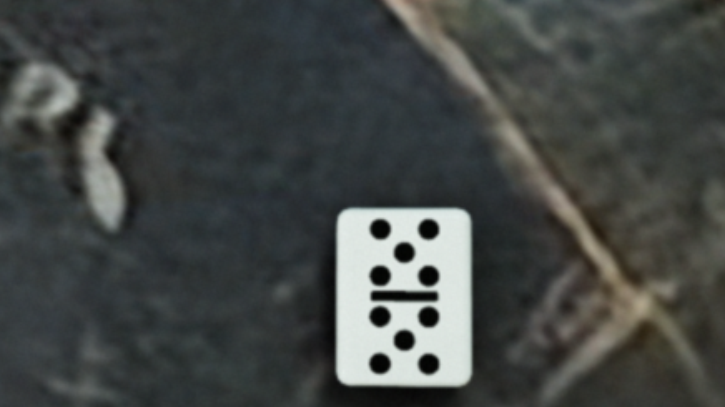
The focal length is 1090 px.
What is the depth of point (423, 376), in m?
0.175
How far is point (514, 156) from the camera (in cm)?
19.0
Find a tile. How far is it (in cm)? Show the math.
Position in the image: (379, 279)
Edge pixels: (404, 208), (404, 387)
Size in pixels = 387 − 208 = 179 px
Real size ≈ 2.9 cm
Distance = focal length × real size / size in pixels = 1090 × 2.9 / 179 = 17.7 cm
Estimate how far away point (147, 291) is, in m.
0.192
